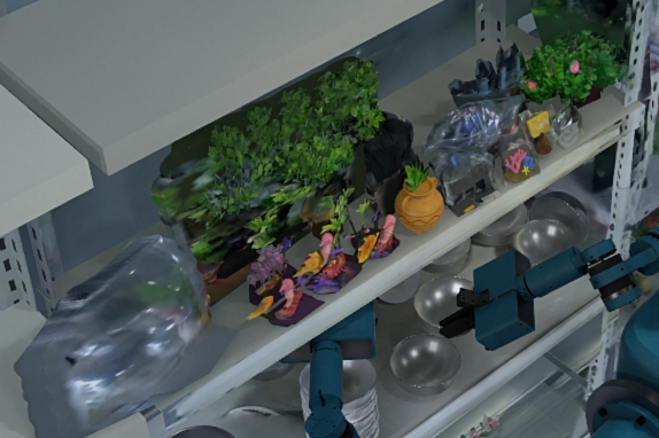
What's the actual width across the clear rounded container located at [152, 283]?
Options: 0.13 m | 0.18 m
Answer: 0.18 m
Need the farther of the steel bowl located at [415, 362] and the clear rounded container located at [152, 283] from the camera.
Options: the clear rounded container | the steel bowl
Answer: the steel bowl
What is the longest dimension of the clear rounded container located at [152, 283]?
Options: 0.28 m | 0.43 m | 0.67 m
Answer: 0.28 m
